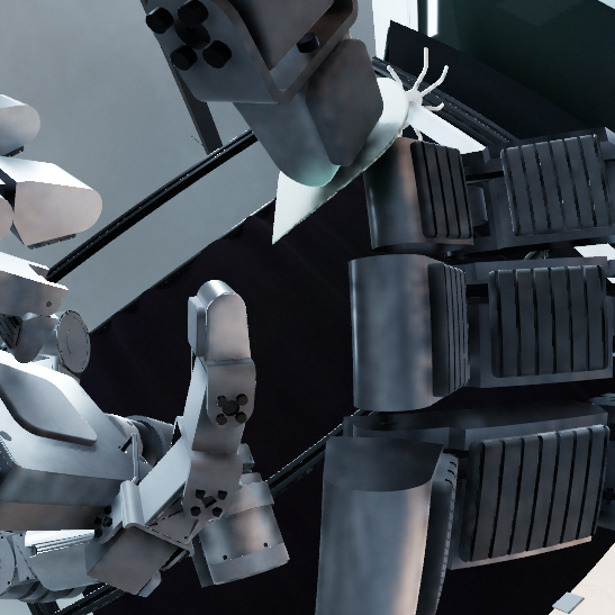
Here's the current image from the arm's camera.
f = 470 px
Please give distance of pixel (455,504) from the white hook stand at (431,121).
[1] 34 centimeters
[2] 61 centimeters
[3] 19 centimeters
1

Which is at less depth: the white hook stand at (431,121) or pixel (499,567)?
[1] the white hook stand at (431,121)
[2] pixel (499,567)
1

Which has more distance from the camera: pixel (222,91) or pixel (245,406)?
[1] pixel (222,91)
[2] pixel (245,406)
2

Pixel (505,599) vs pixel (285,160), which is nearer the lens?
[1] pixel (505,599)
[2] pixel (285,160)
2

